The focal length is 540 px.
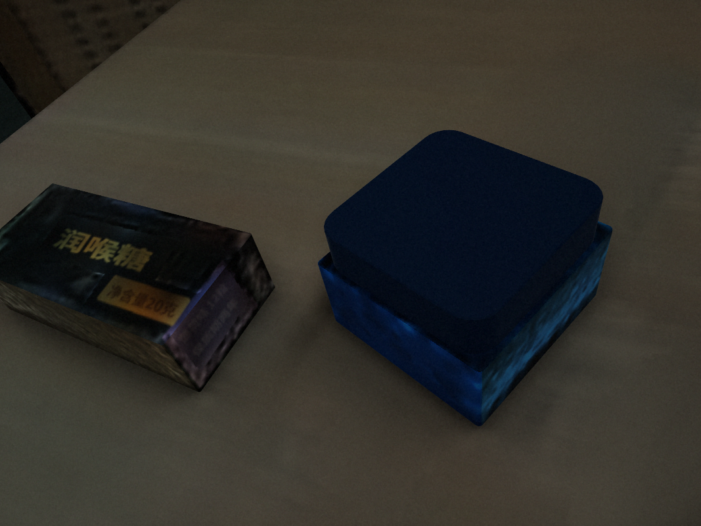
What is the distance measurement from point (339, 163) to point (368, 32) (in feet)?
0.43

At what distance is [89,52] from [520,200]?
1.291ft

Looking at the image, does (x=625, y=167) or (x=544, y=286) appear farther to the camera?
(x=625, y=167)

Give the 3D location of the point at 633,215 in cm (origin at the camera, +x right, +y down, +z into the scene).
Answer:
(10.4, -1.7, 20.5)

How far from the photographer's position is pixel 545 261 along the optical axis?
0.454ft

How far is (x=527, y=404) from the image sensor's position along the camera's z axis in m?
0.16

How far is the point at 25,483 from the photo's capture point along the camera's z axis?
0.564 ft

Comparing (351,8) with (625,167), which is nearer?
(625,167)

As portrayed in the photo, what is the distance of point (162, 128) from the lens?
30.8 centimetres

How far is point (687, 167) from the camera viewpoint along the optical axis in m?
0.22

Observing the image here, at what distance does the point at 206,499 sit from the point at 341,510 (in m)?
0.04

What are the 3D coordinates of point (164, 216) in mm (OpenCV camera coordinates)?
(-71, -18, 204)

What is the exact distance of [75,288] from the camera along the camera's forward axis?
0.609 feet

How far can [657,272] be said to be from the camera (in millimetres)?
187

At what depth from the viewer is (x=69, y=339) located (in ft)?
0.69

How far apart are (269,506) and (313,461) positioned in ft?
0.06

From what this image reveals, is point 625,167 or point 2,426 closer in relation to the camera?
point 2,426
